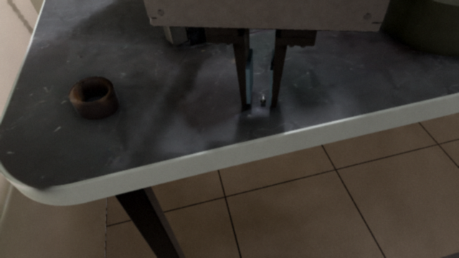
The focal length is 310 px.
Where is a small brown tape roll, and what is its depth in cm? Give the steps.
Position in the image: (101, 83)
Endpoints: (74, 108), (114, 88)
Apparent span = √((114 − 74)² + (108 − 88)²) = 45 px
Physical span ≈ 3.9 cm
Distance = focal length × physical span / apparent span = 310 × 3.9 / 45 = 26.9 cm
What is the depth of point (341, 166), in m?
1.100
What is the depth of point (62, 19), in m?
0.409
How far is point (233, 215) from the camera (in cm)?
100.7
